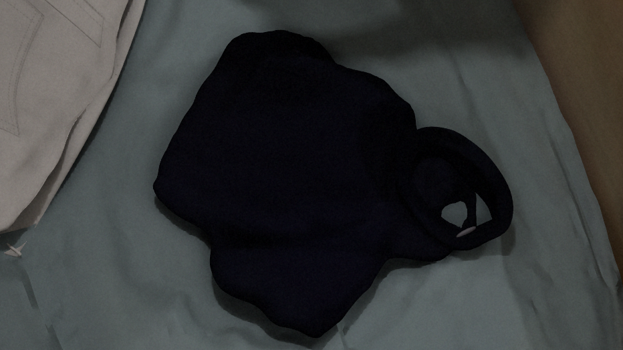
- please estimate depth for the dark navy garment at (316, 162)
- 1.77 m
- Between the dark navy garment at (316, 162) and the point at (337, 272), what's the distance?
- 0.09 m
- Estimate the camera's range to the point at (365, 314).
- 1.77 m
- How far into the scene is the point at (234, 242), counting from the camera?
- 1.74 m
